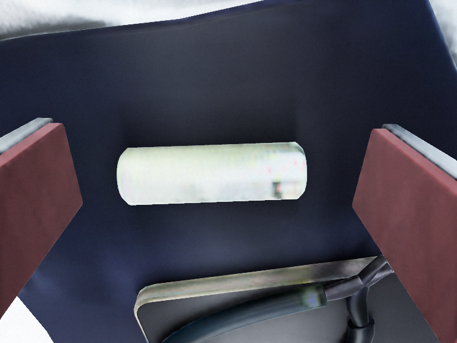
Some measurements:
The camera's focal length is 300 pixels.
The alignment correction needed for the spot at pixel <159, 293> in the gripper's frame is 1 inch left and 3 inches down.
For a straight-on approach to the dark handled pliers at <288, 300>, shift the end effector 1 inch to the right and 3 inches down.
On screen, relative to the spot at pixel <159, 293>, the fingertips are higher.
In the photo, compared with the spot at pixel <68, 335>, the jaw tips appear higher.
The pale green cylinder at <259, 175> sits 1 inch from the gripper's fingertips.
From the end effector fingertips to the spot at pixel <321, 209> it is 3 inches.
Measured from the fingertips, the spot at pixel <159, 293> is 4 inches away.
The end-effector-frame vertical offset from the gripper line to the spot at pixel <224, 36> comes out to 1 inch up.
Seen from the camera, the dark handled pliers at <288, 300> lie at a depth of 5 inches.
